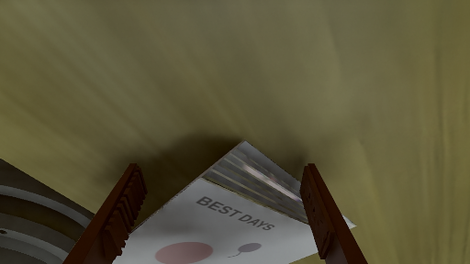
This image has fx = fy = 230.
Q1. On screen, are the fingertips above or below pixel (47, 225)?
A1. Above

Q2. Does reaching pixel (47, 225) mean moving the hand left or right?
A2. left

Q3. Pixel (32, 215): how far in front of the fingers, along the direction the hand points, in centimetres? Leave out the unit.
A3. 1.7

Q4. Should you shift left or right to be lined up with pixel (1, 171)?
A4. left

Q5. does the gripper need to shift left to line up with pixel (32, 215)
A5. Yes

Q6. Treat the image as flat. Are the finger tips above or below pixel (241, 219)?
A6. Above

